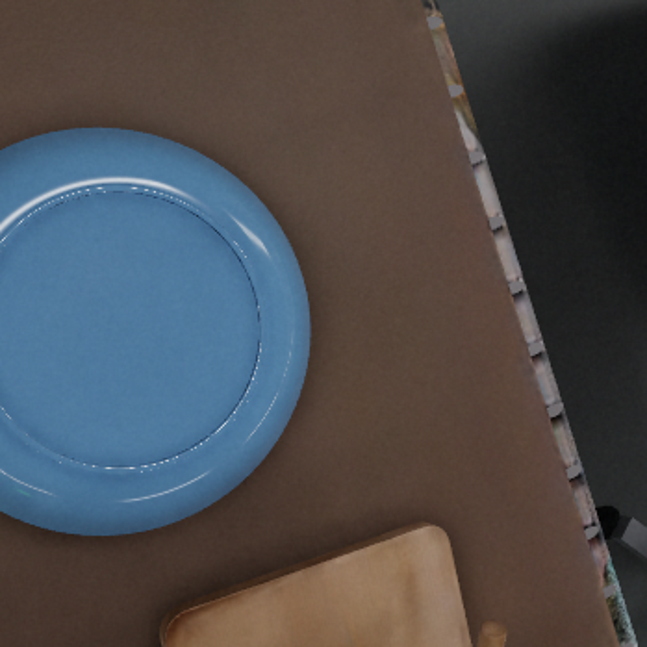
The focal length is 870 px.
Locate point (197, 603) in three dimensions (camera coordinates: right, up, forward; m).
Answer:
(-0.062, -0.138, 0.433)

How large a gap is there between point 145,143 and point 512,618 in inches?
13.17

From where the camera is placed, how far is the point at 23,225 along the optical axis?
391 millimetres

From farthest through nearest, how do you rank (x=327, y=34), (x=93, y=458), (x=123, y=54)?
(x=327, y=34) > (x=123, y=54) > (x=93, y=458)

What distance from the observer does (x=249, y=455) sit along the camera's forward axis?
431mm

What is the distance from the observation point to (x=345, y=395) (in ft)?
1.555

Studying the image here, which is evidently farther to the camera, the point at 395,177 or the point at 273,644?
the point at 395,177

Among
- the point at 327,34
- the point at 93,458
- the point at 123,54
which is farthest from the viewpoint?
the point at 327,34

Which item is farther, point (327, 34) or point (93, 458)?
point (327, 34)

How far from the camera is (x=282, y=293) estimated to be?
1.428ft

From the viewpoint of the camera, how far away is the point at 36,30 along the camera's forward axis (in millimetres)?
426

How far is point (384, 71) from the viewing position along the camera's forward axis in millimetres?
489

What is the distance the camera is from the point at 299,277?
455mm

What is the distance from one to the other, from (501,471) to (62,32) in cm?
33.1

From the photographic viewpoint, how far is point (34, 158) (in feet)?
1.320

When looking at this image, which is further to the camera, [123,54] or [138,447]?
[123,54]

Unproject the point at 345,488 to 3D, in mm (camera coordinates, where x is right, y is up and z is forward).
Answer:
(12, -89, 472)

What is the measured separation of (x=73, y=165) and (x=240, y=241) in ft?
0.270

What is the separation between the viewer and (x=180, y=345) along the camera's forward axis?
417 mm

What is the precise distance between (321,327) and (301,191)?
73mm

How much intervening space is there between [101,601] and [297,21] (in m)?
0.313

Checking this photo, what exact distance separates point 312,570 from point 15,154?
0.247 m

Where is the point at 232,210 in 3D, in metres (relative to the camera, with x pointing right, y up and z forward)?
(-0.043, 0.055, 0.428)
